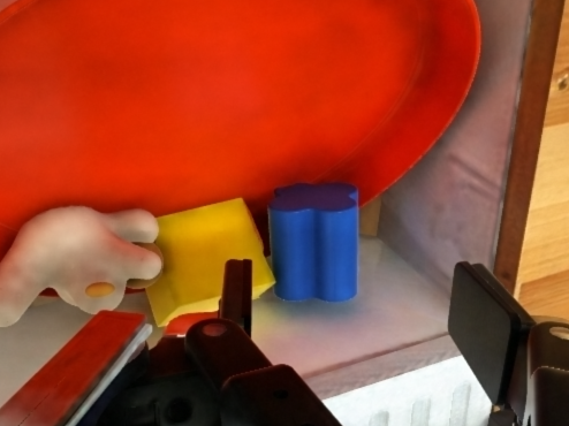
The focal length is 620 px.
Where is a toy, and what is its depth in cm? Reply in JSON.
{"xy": [93, 279], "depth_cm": 21.3}
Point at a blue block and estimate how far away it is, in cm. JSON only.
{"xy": [303, 241], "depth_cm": 24.3}
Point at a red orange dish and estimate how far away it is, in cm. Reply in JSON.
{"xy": [120, 107], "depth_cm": 18.6}
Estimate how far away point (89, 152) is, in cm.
20.0
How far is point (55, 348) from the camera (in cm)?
24.4
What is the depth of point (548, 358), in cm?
11.3
